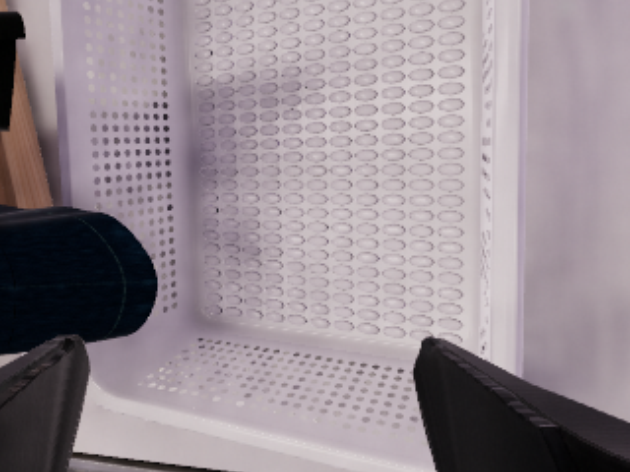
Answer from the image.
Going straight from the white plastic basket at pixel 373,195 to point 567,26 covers 5 inches.
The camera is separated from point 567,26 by 13 inches.
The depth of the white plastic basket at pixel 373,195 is 15 inches.
